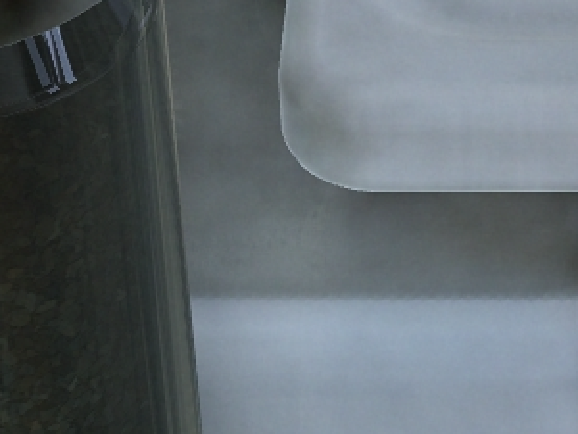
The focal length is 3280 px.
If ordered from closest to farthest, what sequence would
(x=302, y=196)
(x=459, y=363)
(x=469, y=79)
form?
(x=469, y=79) < (x=459, y=363) < (x=302, y=196)

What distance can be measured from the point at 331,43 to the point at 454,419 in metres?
0.05

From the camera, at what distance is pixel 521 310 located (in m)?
0.39

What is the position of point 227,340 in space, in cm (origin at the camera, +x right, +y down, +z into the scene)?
(-0.7, 1.5, 38.6)

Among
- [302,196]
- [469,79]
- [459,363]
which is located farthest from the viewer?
[302,196]

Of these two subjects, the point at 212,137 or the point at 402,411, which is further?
the point at 212,137

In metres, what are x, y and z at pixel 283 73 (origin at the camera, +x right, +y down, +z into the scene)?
(-0.001, -0.016, 0.360)

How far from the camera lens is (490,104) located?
35.2 centimetres

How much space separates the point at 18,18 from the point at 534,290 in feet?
0.38

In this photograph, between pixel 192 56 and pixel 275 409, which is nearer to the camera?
pixel 275 409

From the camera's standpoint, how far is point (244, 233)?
40.2 centimetres

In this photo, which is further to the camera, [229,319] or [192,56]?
[192,56]

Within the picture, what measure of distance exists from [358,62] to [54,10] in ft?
0.23

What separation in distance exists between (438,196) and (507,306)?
0.90 inches

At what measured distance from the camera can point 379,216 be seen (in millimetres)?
403

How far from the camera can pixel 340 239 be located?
1.312 ft

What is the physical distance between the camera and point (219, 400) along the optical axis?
0.38 m

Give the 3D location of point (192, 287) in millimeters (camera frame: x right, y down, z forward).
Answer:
(-11, 8, 394)

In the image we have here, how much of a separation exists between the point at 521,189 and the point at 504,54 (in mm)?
15

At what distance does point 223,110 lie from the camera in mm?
422

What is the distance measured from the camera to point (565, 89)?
352 mm

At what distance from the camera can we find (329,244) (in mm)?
399
